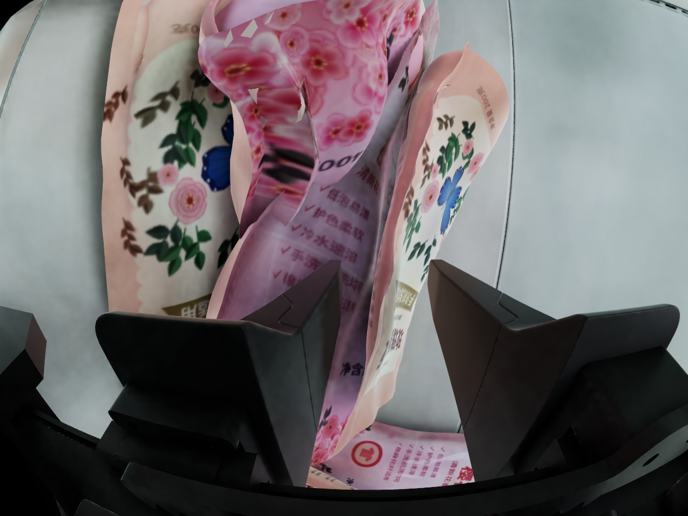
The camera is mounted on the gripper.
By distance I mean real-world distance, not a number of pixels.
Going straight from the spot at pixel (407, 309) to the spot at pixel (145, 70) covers 15.0 centimeters.
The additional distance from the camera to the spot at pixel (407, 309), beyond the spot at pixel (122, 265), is 7.3 centimeters.
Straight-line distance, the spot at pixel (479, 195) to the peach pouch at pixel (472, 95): 14.5 centimeters.
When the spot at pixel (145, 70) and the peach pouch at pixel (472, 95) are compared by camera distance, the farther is the peach pouch at pixel (472, 95).
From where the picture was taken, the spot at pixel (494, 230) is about 24.0 centimeters away.
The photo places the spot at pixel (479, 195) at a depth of 24.5 centimeters.
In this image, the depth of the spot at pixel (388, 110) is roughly 10.2 centimeters.
